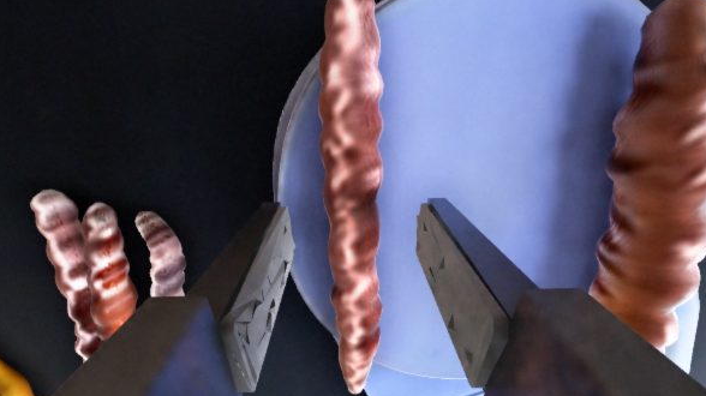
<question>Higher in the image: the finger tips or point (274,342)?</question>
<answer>the finger tips</answer>
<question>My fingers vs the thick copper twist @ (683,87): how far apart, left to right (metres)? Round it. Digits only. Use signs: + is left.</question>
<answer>-0.08</answer>
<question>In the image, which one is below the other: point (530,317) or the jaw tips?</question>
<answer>point (530,317)</answer>
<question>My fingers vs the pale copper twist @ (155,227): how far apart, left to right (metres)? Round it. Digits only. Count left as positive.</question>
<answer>+0.09</answer>
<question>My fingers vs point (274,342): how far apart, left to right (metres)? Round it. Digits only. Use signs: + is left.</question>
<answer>+0.04</answer>
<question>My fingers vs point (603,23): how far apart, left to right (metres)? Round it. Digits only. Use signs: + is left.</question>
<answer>-0.07</answer>
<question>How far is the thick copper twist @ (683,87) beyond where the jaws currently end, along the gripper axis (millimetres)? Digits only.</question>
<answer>9</answer>
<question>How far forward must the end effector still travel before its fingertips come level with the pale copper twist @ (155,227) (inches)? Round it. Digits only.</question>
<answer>2</answer>
